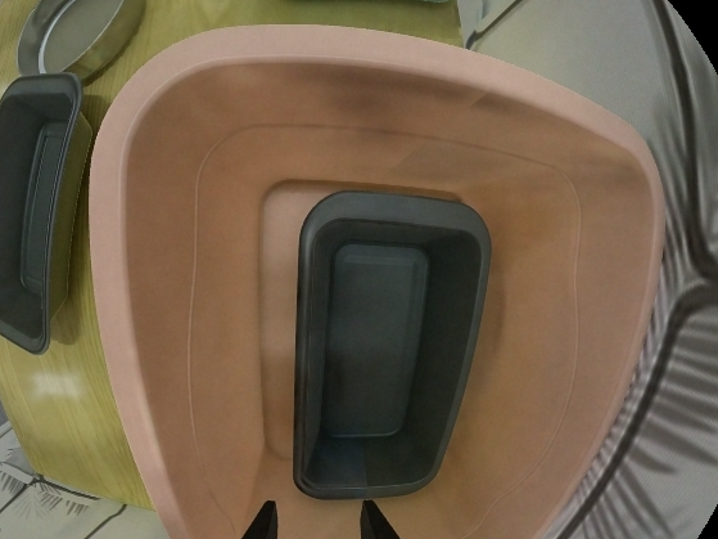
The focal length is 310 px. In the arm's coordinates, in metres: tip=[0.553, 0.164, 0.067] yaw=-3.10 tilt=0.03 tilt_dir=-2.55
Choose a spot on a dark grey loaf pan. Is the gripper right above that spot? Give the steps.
Dark grey loaf pan: pixel (394, 380)
Where the gripper would land: (311, 356)
Gap right in the image ≈ 0.077 m
Gap up in the image ≈ -0.049 m
Image right, in the arm's axes = (cos(yaw), sin(yaw)) = (cos(-3.10), sin(-3.10)) = (-0.999, -0.042)
Image up, in the arm's axes = (-sin(yaw), cos(yaw)) = (0.042, -0.999)
Move = gap right × image right + gap up × image up = 0.077 × (-0.999, -0.042) + (-0.049) × (0.042, -0.999) = (-0.079, 0.046) m
New position = tip + move = (0.553, 0.164) + (-0.079, 0.046) = (0.474, 0.210) m
Distance to move = √((-0.079)² + 0.046²) = 0.091 m
Lined up (within 0.02 m)? 0.091 ≥ 0.02, so no
